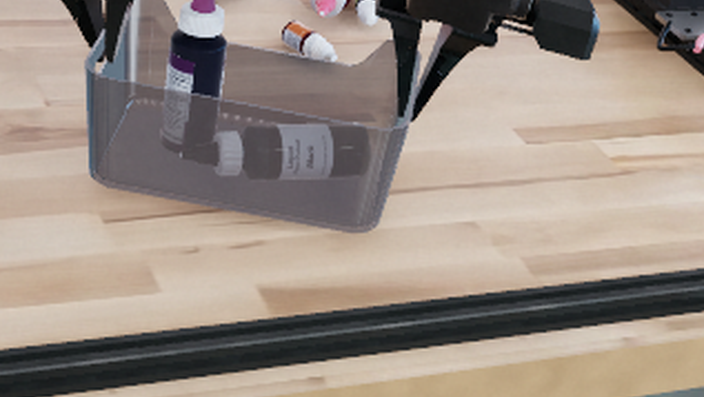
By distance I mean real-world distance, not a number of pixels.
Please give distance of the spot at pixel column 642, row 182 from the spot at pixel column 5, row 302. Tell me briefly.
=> Close to 45.6cm.
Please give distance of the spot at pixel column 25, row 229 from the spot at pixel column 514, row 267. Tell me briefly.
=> Close to 29.5cm.
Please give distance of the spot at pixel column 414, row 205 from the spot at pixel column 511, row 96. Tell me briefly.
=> Close to 19.5cm.
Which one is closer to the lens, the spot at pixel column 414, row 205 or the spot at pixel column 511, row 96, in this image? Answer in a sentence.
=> I'd say the spot at pixel column 414, row 205.
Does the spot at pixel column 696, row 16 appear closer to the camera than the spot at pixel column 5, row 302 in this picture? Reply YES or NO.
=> NO
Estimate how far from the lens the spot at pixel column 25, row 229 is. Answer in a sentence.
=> It's about 91.4cm away.
